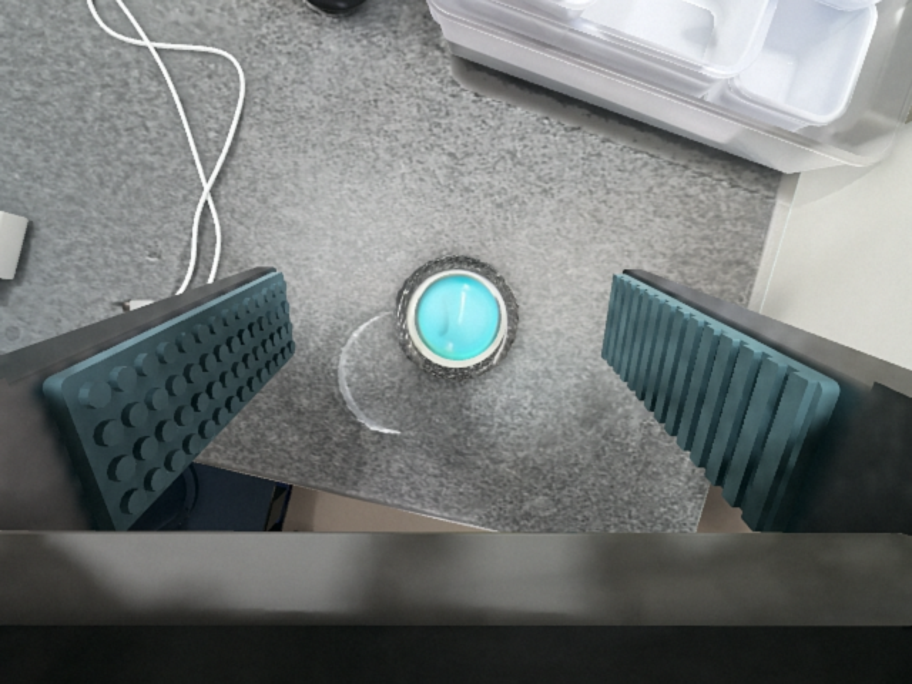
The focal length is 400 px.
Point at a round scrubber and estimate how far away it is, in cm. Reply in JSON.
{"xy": [439, 298], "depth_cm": 24.3}
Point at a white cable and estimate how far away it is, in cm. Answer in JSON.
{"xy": [197, 214], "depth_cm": 27.9}
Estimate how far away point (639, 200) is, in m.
0.293
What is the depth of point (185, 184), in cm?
28.5
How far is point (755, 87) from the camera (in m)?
0.284
